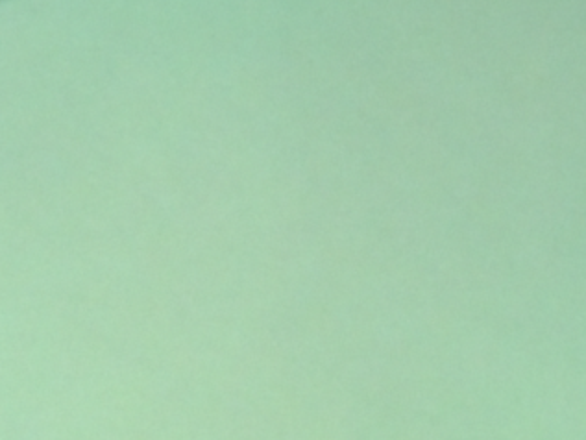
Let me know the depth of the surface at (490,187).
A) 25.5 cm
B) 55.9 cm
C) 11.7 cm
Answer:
A) 25.5 cm
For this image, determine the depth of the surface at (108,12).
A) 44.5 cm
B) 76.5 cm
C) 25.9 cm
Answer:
C) 25.9 cm
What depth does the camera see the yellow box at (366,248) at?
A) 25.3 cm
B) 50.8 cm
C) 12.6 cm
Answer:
A) 25.3 cm
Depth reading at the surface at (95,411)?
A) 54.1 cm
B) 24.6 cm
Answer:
B) 24.6 cm
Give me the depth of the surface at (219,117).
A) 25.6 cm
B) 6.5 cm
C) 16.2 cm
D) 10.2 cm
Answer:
A) 25.6 cm
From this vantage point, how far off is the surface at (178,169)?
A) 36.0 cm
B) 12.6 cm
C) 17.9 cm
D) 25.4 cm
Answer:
D) 25.4 cm
